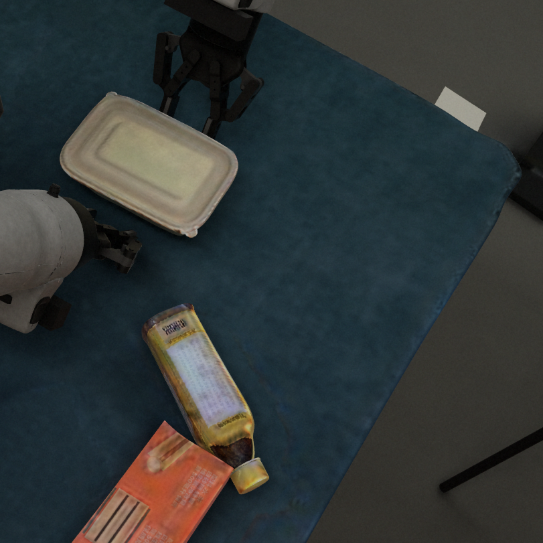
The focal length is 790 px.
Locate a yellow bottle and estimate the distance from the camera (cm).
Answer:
(172, 333), 81.1 cm

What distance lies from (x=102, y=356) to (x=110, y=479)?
0.136 metres

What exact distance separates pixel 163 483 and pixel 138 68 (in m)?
0.554

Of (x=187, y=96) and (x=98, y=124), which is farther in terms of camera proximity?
(x=187, y=96)

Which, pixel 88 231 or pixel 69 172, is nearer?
pixel 88 231

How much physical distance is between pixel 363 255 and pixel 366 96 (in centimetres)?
24.0

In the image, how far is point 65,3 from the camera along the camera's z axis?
1.074 meters

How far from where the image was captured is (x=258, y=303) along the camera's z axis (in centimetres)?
90.4

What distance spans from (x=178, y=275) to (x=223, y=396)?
184 mm

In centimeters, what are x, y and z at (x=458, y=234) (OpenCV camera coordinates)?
(23.1, -4.5, 97.8)

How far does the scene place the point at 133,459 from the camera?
806 mm

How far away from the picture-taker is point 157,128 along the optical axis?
3.054 ft

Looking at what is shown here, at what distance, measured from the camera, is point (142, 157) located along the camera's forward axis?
91.1cm

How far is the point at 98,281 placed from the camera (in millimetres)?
894

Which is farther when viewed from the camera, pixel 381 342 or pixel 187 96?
pixel 187 96

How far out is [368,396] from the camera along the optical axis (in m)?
0.868

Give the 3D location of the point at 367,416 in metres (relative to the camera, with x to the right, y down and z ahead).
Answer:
(0.106, 0.159, 0.857)

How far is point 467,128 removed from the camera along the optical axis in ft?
3.460
